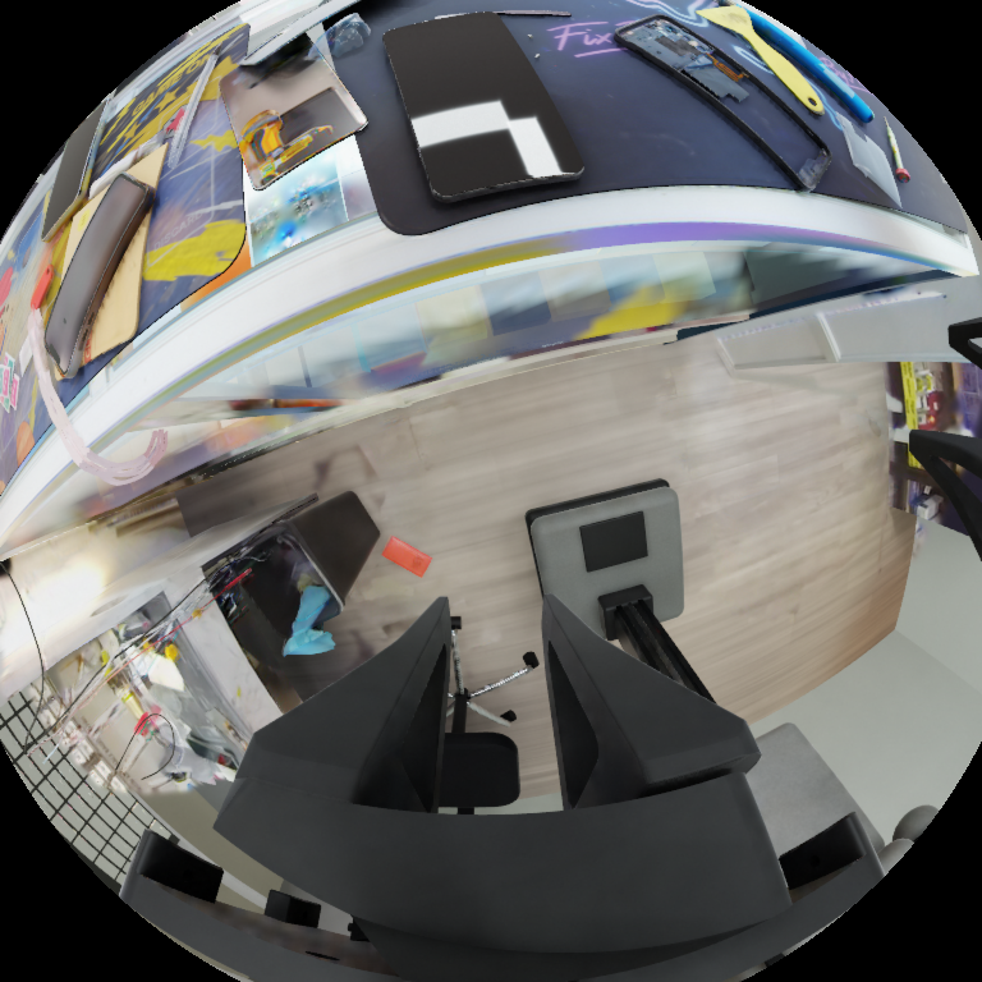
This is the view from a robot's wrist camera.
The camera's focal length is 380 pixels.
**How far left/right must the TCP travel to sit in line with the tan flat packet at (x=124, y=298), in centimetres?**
For the tan flat packet at (x=124, y=298): 23.7 centimetres left.

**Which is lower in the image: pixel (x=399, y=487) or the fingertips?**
In the image, the fingertips appear lower than pixel (x=399, y=487).

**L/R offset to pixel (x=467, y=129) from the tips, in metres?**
Around 0.012 metres left.

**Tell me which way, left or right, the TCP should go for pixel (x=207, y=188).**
left

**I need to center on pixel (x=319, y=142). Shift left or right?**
The answer is left.

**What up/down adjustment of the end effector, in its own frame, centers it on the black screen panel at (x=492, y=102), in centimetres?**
The up/down offset of the black screen panel at (x=492, y=102) from the tool axis, in the end effector's frame, is 20.9 centimetres up.

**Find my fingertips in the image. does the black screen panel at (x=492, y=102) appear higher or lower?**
The black screen panel at (x=492, y=102) is higher in the image.

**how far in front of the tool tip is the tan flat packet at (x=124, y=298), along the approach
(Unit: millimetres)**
Approximately 90 millimetres.

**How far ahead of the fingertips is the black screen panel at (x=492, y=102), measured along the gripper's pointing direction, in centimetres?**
Approximately 9.8 centimetres.

